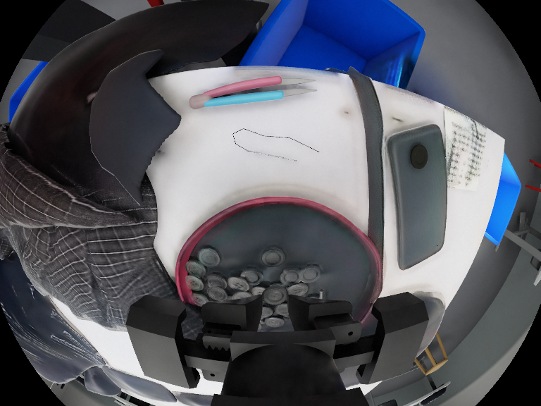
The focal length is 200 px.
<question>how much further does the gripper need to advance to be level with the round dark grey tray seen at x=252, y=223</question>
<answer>0.7 centimetres</answer>
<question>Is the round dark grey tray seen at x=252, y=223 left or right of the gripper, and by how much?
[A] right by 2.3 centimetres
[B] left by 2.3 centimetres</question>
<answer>B</answer>
